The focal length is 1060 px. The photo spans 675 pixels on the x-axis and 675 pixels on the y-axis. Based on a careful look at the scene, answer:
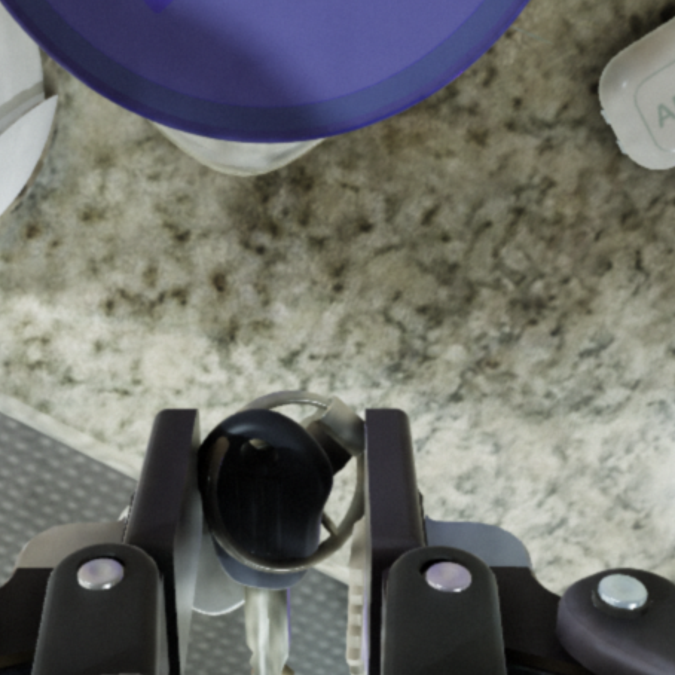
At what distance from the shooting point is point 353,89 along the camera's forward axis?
0.20 meters

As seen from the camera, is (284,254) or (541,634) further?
(284,254)

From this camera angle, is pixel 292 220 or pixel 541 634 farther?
pixel 292 220

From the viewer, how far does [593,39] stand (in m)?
0.37

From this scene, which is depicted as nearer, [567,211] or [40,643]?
[40,643]

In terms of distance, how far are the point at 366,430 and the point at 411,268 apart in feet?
0.83

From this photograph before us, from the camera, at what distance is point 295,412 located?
1.380 ft

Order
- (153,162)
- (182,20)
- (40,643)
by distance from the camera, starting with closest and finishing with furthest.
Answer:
(40,643), (182,20), (153,162)

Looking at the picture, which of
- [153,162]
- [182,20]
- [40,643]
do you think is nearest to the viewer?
[40,643]

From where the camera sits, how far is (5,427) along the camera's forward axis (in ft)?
4.93

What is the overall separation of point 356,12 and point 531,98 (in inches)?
7.71

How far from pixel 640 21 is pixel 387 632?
31.0 centimetres

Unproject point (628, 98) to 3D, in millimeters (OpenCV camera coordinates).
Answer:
(96, -79, 355)

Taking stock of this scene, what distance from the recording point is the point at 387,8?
0.629 ft

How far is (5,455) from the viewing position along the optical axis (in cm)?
152.1

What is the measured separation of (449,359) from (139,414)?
4.89 inches

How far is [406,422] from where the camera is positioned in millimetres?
152

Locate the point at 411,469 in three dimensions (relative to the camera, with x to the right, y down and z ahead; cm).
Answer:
(1.0, 1.7, 14.0)

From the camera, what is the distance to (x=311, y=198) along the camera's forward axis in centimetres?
38.5

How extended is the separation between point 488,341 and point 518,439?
0.05 meters

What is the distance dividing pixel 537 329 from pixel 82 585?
32.0 cm

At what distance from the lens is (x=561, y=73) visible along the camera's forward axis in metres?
0.37

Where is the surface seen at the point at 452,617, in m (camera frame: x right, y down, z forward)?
(0.012, 0.028, 0.107)
